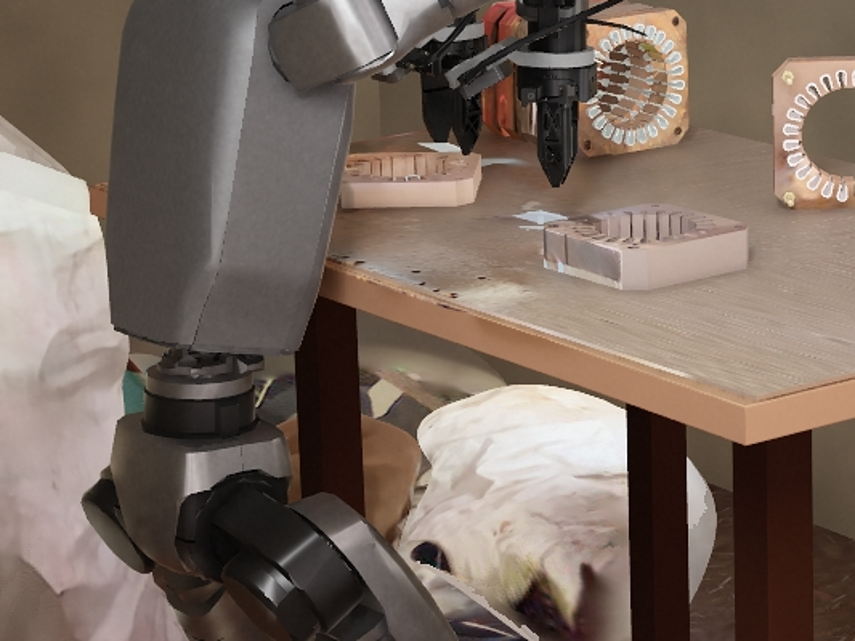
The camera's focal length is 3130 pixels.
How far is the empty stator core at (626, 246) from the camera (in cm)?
249.8
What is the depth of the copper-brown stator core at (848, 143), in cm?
271.8
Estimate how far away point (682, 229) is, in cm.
252.9
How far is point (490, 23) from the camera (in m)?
2.99
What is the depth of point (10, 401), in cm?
360.8
